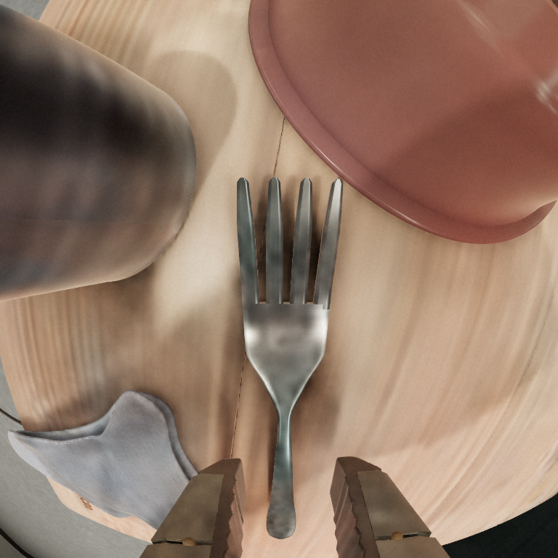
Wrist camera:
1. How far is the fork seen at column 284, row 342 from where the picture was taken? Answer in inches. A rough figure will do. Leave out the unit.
4
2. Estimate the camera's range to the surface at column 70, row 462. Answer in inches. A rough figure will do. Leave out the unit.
4
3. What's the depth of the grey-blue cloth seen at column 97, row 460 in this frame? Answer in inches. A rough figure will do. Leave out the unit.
4
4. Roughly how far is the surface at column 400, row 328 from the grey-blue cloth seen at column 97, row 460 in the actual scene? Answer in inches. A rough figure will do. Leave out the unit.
7
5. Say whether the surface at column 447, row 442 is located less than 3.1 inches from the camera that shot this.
No
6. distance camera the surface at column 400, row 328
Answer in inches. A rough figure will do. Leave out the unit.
4
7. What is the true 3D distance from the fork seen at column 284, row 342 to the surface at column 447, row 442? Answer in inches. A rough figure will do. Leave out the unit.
4
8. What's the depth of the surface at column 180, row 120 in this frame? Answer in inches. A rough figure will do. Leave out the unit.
3
